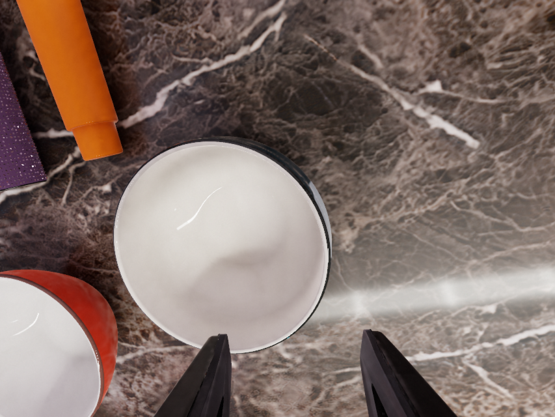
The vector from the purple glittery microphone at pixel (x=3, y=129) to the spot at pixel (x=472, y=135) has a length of 11.2 inches.
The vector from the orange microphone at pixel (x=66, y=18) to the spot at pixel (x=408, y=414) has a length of 9.2 inches.
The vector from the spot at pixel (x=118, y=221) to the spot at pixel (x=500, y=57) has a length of 8.6 inches.
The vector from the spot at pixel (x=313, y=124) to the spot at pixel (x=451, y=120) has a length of 3.0 inches.
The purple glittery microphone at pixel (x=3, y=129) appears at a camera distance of 7.6 inches.
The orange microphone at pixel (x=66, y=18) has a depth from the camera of 6.8 inches.
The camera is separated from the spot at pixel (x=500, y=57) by 6.8 inches.
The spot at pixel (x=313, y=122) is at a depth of 7.6 inches.
